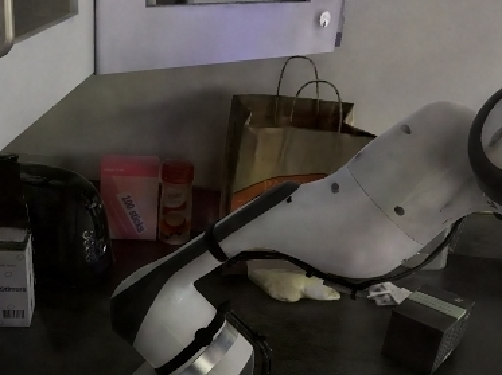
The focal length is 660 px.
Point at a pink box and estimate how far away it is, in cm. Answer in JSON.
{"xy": [131, 188], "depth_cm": 136.6}
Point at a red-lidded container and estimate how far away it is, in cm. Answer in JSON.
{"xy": [175, 178], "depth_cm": 133.5}
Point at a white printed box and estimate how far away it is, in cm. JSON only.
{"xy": [2, 281], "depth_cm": 106.5}
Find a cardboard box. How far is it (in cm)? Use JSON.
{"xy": [444, 325], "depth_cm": 101.3}
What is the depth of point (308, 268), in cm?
68.0
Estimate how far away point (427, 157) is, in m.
0.573
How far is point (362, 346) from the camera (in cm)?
110.8
